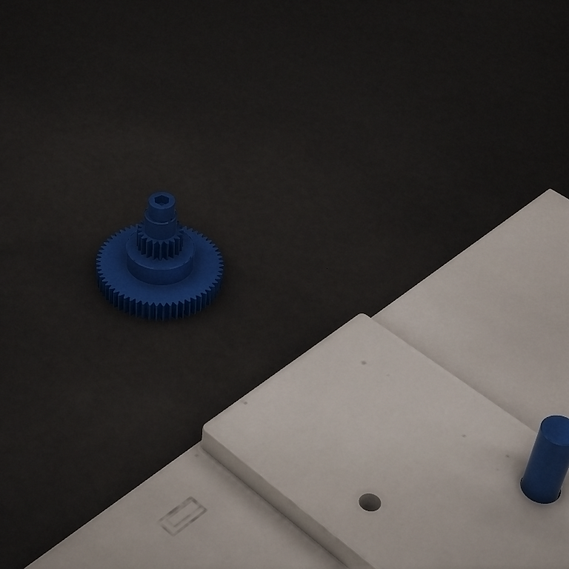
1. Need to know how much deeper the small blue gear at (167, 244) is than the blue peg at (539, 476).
0.090 metres
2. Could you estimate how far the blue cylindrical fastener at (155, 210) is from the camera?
0.597 metres
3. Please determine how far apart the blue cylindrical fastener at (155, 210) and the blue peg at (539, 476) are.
0.214 metres
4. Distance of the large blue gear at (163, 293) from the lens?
0.611 metres
